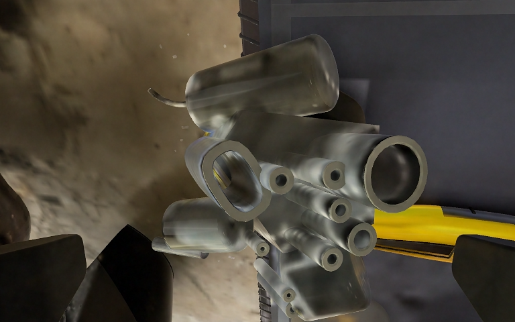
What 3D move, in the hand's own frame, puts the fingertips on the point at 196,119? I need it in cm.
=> Left: 2.3 cm, up: 2.3 cm, forward: 4.1 cm.
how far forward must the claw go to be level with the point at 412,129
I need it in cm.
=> About 6.2 cm.
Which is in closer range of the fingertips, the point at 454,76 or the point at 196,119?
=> The point at 196,119.
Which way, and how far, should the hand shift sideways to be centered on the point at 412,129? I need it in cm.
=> Right: 5.8 cm.
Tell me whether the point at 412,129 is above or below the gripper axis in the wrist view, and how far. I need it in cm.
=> Up: 1.5 cm.
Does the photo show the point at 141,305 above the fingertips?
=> No.
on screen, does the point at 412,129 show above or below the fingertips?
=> Above.
